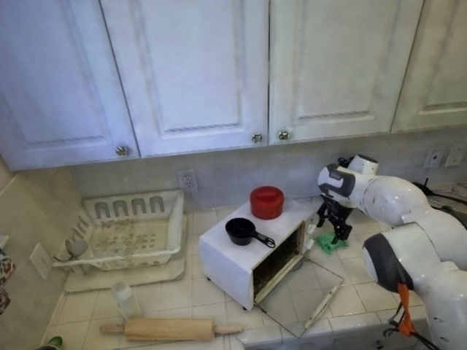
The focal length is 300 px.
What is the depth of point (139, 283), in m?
1.098
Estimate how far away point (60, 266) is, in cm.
107.9
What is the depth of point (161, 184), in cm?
132.3
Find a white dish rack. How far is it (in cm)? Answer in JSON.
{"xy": [165, 246], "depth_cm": 122.5}
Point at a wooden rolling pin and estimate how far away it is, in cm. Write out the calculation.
Position in the image: (145, 331)
Edge pixels: (99, 328), (242, 328)
Apparent span = 242 − 99 = 143 px
Actual span ≈ 44.2 cm
Depth = focal length × actual span / apparent span = 300 × 44.2 / 143 = 92.7 cm
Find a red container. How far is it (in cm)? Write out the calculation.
Position in the image: (268, 200)
Edge pixels: (250, 203), (283, 203)
Apparent span = 283 − 250 = 33 px
Actual span ≈ 11.4 cm
Depth = focal length × actual span / apparent span = 300 × 11.4 / 33 = 103.6 cm
